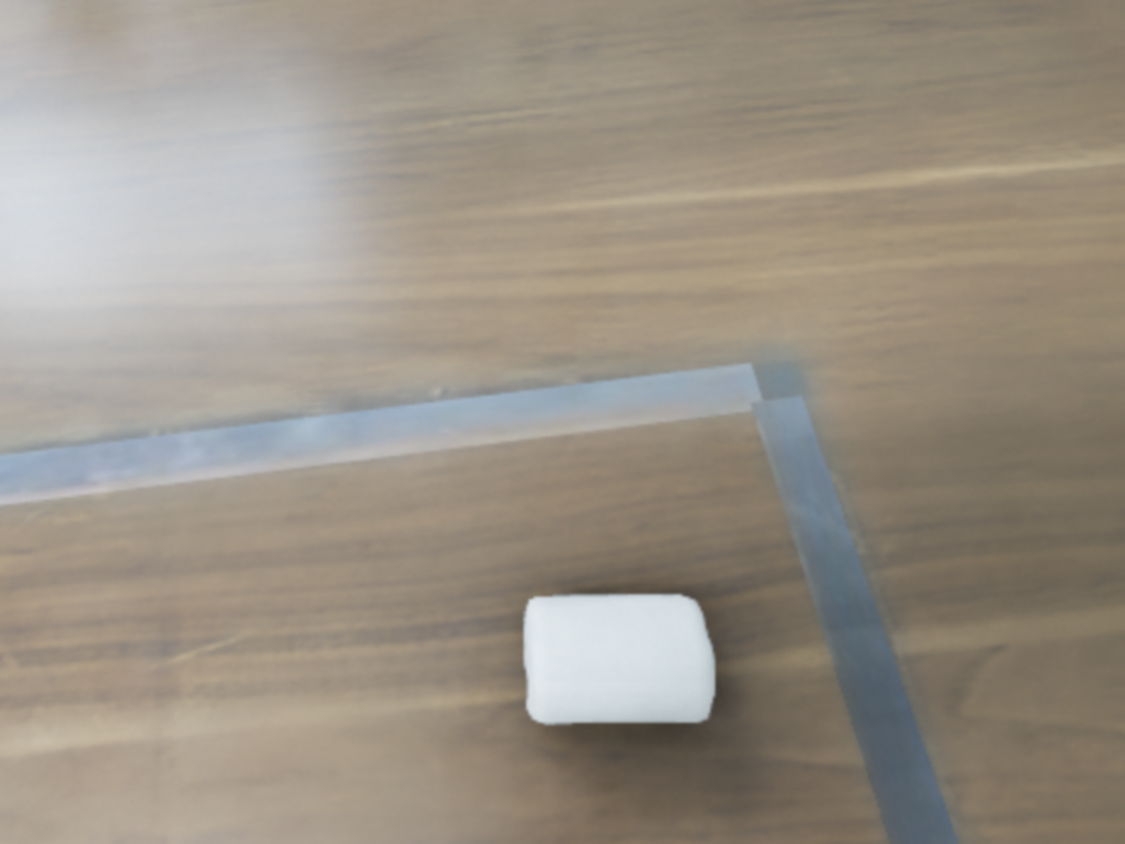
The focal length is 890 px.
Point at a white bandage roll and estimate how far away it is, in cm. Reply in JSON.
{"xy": [646, 665], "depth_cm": 23.2}
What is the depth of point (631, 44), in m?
0.39
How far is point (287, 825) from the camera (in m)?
0.24
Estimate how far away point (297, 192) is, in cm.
35.6
